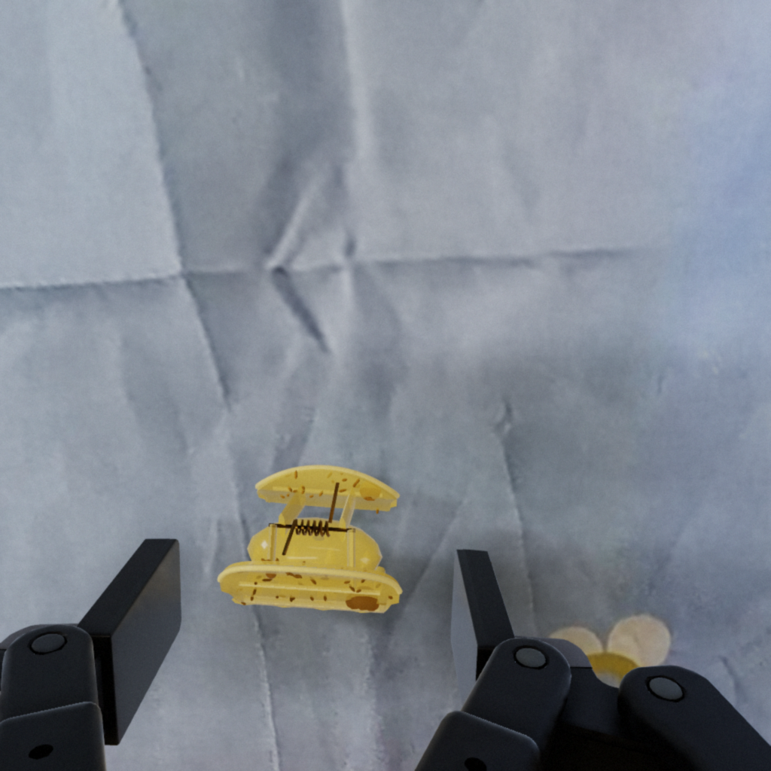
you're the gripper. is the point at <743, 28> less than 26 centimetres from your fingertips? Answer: Yes
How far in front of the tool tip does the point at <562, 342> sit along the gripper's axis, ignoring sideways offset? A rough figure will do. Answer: 2 centimetres
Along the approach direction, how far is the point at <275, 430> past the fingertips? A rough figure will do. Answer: 2 centimetres
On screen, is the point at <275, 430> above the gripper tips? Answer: Yes
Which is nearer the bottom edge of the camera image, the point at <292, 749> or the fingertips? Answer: The point at <292, 749>
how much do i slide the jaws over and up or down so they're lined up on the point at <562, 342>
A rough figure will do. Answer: Right by 6 centimetres and up by 5 centimetres
